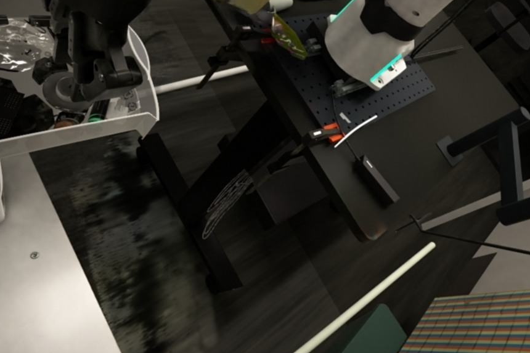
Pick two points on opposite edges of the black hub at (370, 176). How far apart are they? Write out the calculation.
True span: about 9.2 cm
Edges: (359, 162), (392, 203)
Span in pixels = sqrt((392 - 359)^2 + (203 - 162)^2) = 53 px
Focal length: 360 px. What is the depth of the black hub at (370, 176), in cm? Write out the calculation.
Depth = focal length * true span / span in pixels = 360 * 9.2 / 53 = 62.5 cm
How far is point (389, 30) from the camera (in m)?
0.625
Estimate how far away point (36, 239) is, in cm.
38.6
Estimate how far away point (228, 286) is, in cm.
121.1
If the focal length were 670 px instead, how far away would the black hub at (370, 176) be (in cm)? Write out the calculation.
Depth = focal length * true span / span in pixels = 670 * 9.2 / 53 = 116.3 cm
